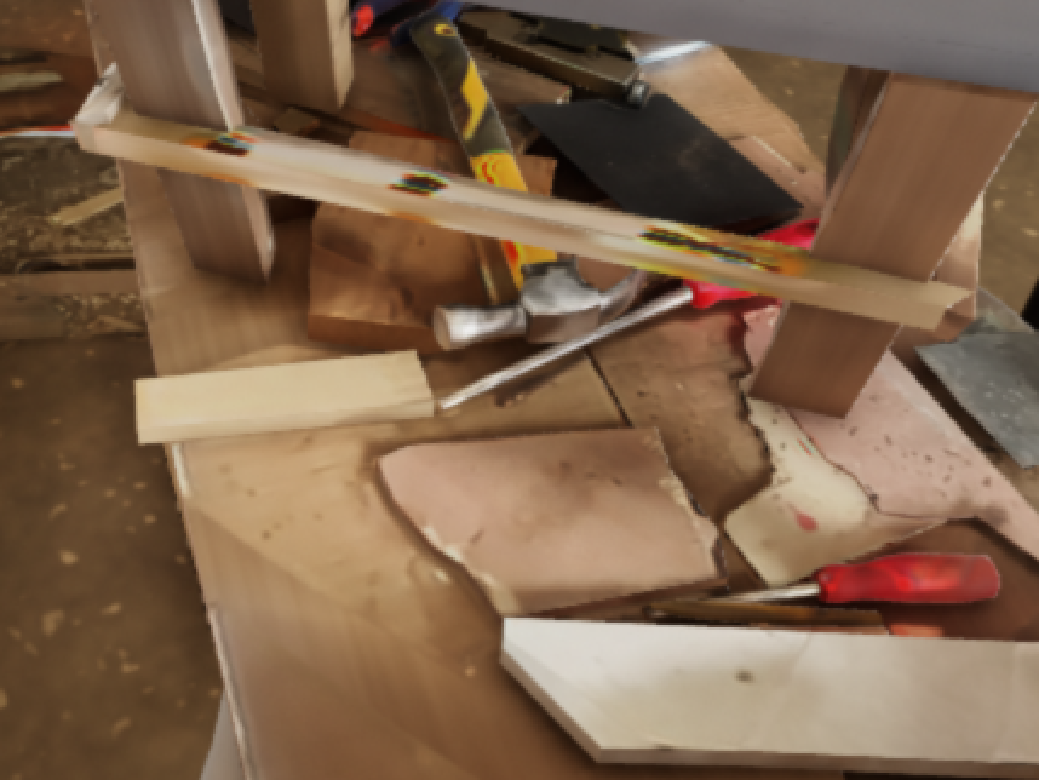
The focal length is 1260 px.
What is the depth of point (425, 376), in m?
0.644
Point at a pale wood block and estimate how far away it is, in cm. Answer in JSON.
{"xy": [393, 379], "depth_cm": 64.3}
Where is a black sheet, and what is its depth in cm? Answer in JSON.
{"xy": [672, 168], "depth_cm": 76.6}
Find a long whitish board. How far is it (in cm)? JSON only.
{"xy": [807, 703], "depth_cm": 50.1}
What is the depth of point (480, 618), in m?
0.548
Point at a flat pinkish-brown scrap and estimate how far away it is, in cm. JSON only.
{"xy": [517, 507], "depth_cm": 58.4}
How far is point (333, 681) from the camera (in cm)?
52.5
